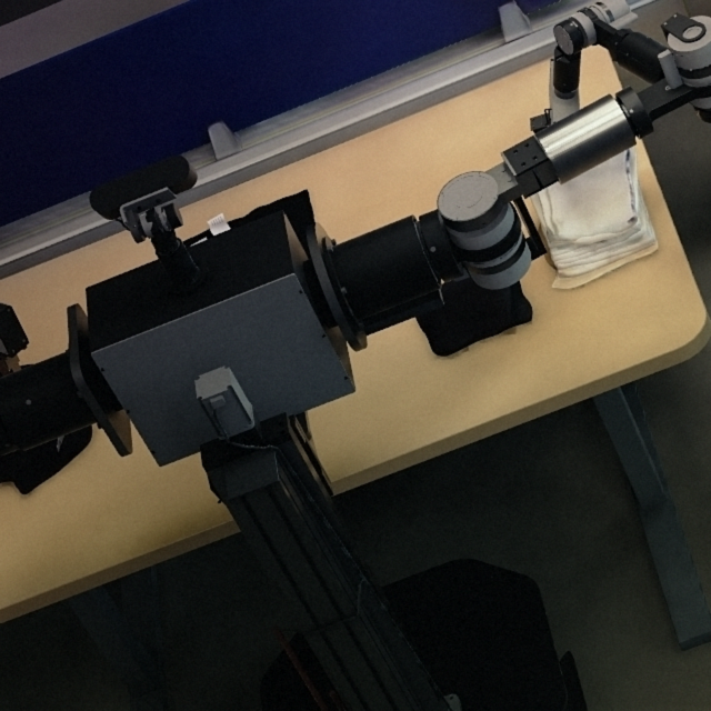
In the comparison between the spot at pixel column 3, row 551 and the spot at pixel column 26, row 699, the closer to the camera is the spot at pixel column 3, row 551.
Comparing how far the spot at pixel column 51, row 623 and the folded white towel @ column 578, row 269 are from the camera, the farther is the spot at pixel column 51, row 623.
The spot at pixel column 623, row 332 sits 411 cm from the camera.
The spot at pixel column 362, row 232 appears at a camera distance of 456 cm.
